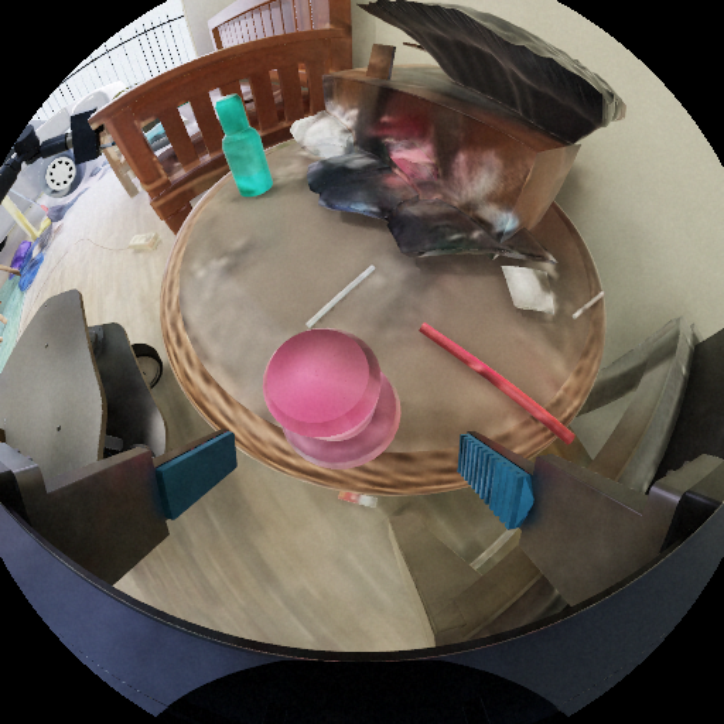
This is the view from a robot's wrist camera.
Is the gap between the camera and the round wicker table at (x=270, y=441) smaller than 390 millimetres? Yes
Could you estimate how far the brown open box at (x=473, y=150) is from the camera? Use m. 0.163 metres
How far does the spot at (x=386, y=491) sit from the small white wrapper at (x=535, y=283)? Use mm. 204 millimetres
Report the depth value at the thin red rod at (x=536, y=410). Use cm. 17.7 centimetres
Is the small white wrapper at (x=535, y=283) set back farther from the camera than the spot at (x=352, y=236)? No
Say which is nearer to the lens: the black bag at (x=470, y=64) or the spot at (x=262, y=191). The black bag at (x=470, y=64)
